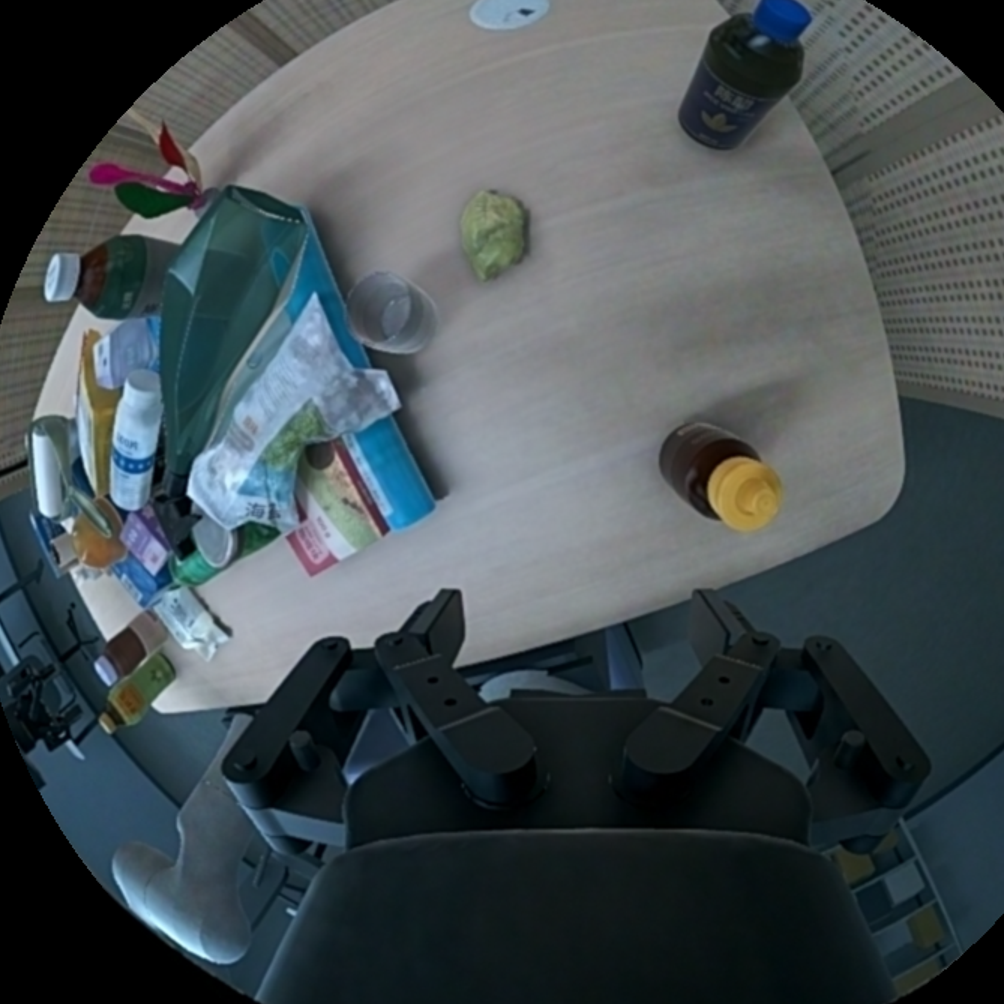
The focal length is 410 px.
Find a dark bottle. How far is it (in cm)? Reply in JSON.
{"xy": [686, 471], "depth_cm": 24.8}
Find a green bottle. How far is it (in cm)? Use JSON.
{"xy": [141, 679], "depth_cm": 37.2}
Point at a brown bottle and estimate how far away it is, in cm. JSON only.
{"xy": [123, 656], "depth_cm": 31.4}
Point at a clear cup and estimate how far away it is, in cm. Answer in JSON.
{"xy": [377, 303], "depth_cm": 25.2}
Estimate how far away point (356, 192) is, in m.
0.238
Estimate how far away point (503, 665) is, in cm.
40.3
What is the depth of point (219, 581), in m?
0.374
